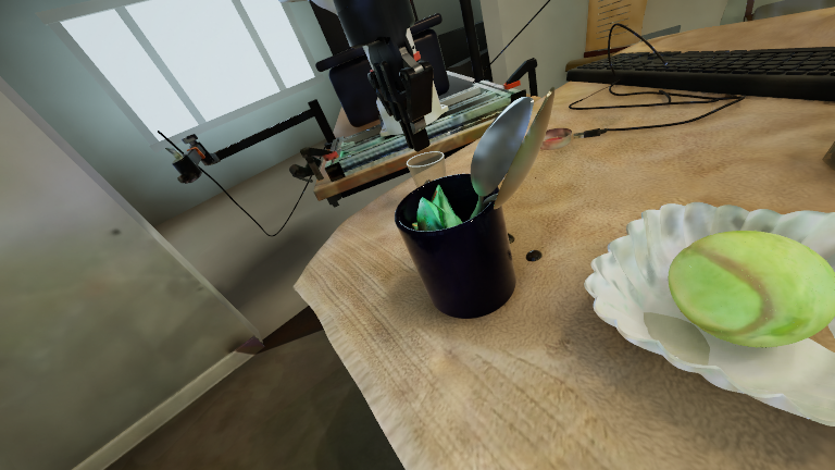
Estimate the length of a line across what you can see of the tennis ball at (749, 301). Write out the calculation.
Real span ≈ 6.1 cm
Endpoints: (748, 346), (753, 230)
Apparent span = √((753 - 748)² + (346 - 230)²) = 116 px
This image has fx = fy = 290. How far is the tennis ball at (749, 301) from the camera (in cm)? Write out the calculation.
Depth = focal length · real span / apparent span = 290 · 6.1 / 116 = 15.2 cm
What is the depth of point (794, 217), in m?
0.180
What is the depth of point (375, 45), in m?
0.317
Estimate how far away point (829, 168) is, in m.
0.249
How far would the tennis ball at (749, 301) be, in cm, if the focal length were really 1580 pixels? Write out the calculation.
Depth = focal length · real span / apparent span = 1580 · 6.1 / 116 = 83.1 cm
